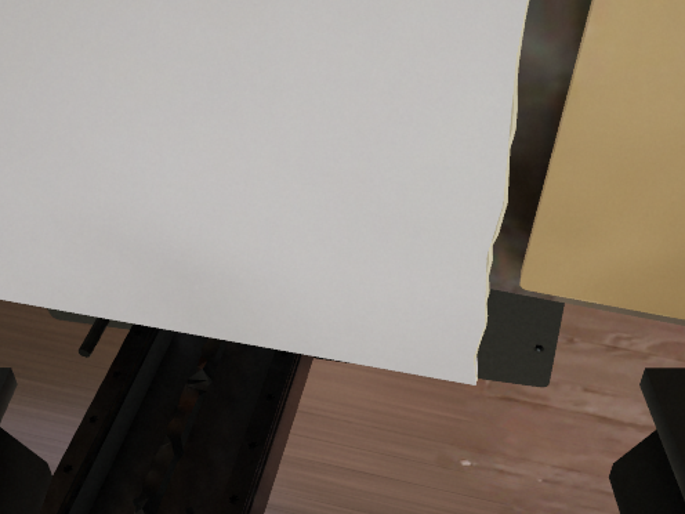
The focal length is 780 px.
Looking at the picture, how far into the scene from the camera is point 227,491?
1.678ft

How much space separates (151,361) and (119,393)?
0.147ft

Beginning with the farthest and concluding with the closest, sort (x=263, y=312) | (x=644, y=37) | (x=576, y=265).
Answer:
(x=263, y=312) → (x=576, y=265) → (x=644, y=37)

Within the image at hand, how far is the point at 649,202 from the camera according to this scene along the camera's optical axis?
11.1 centimetres

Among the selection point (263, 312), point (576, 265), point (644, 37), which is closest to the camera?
point (644, 37)

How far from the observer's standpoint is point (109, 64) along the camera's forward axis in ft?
0.374

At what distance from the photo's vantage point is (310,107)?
11.1cm

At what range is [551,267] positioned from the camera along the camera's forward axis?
0.124m

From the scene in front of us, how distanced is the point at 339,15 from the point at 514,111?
26 millimetres

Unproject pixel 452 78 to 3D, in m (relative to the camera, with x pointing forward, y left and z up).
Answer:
(0.102, -0.014, 0.023)

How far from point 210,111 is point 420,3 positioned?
36mm

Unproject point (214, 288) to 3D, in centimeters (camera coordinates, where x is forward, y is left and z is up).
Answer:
(14.6, 2.4, -0.6)

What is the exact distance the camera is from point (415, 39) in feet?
0.327

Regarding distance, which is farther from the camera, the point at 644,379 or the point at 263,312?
the point at 263,312

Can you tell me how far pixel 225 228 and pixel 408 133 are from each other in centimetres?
3.9

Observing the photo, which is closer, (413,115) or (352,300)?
(413,115)

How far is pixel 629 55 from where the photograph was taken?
96 millimetres

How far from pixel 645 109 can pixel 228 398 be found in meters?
0.537

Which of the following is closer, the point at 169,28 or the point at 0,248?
the point at 169,28

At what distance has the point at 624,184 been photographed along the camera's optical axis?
4.31 inches

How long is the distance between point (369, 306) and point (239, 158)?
0.120 feet

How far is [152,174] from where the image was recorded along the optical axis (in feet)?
0.421

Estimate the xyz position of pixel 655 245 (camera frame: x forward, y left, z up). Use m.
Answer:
(0.116, -0.046, 0.002)
